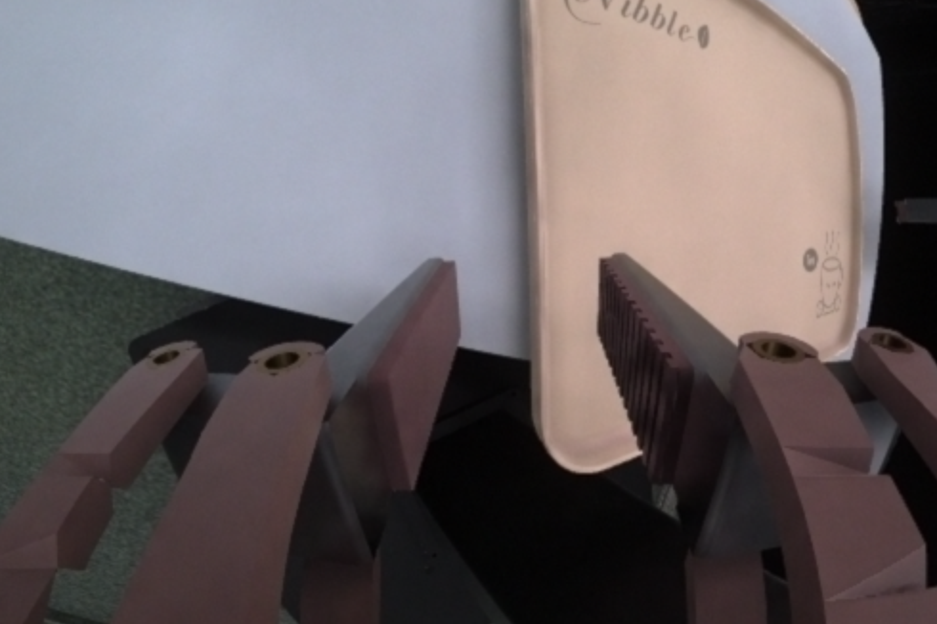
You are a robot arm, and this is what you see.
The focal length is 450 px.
lateral gap from the jaws to the spot at pixel [572, 230]: 1.9 centimeters right
wrist-cam gripper alignment to the spot at pixel [769, 108]: 16.3 centimeters right and 7.7 centimeters up
the spot at pixel [716, 286] horizontal side vs hand: right
approach-axis distance from fingertips to the spot at pixel [716, 286]: 12.0 centimeters
the spot at pixel [769, 108] forward separation from fingertips along the gripper's pointing direction: 17.7 centimeters
fingers to the spot at pixel [572, 230] forward along the approach axis: 7.4 centimeters
